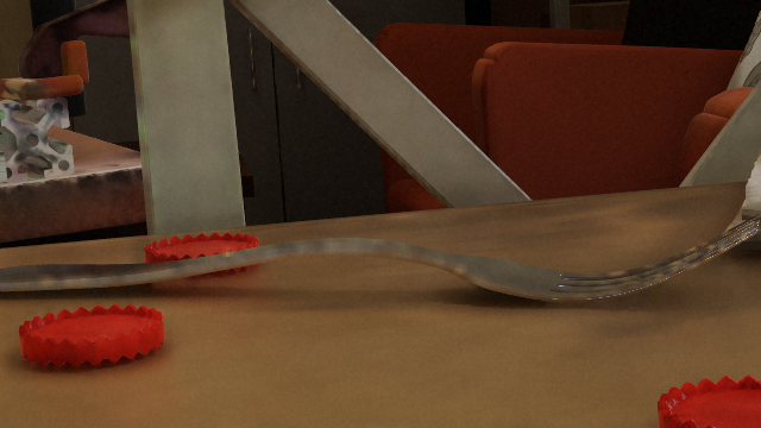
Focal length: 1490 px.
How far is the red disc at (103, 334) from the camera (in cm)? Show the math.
Actual size ≈ 3.1 cm
Opposite edges: (19, 340), (163, 330)
Size in the image = √((163 − 19)² + (340 − 330)²) = 144 px
Depth = focal length × actual size ÷ size in the image = 1490 × 3.1 ÷ 144 = 32.1 cm
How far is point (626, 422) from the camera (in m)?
0.26
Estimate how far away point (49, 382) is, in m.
0.31
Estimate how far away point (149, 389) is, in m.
0.30
